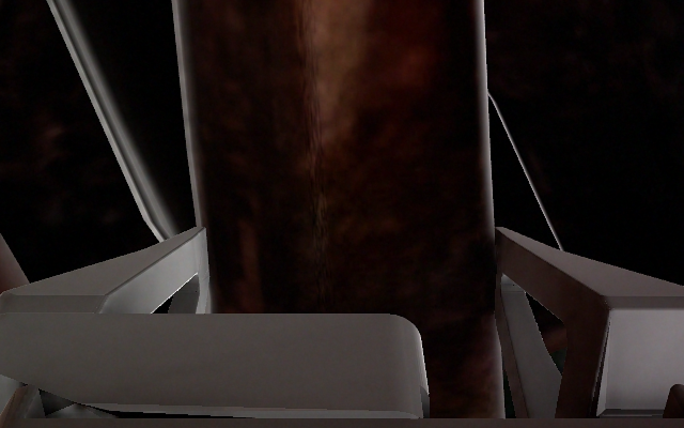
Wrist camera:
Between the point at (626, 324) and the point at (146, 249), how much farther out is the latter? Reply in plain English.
Relative to the camera, the point at (146, 249) is deeper than the point at (626, 324) by 4.2 cm.
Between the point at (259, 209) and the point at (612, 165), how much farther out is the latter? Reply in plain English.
Relative to the camera, the point at (612, 165) is deeper than the point at (259, 209) by 3.1 cm.
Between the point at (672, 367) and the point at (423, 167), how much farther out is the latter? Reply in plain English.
Relative to the camera, the point at (423, 167) is deeper than the point at (672, 367) by 5.1 cm.
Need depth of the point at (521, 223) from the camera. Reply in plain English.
From the lens, the point at (521, 223) is about 25.5 cm away.
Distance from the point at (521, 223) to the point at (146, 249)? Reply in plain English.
The actual distance between the point at (146, 249) and the point at (521, 223) is close to 13.7 cm.
